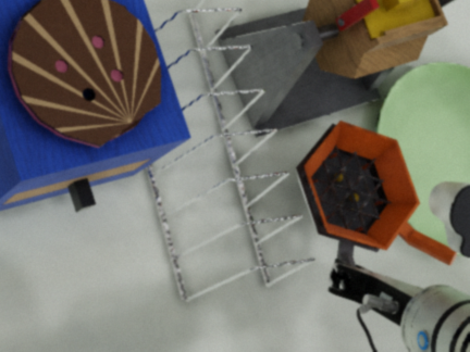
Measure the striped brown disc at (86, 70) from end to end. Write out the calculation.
Real span ≈ 10.9 cm
Edge pixels: (38, 4), (127, 126)
Span in pixels = √((127 - 38)² + (126 - 4)²) = 151 px
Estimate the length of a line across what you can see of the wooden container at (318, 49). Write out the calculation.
Real span ≈ 19.4 cm
Edge pixels: (233, 77), (442, 10)
Span in pixels = √((442 - 233)² + (77 - 10)²) = 219 px
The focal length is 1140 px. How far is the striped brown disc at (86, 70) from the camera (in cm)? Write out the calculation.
Depth = focal length · real span / span in pixels = 1140 · 10.9 / 151 = 82.3 cm
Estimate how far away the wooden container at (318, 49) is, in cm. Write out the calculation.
Depth = focal length · real span / span in pixels = 1140 · 19.4 / 219 = 101.0 cm
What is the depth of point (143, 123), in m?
0.850
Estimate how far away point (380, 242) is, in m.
0.970
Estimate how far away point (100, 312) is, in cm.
91.9
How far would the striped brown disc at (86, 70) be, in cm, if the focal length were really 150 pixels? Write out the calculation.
Depth = focal length · real span / span in pixels = 150 · 10.9 / 151 = 10.8 cm
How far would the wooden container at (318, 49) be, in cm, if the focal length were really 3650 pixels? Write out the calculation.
Depth = focal length · real span / span in pixels = 3650 · 19.4 / 219 = 323.3 cm
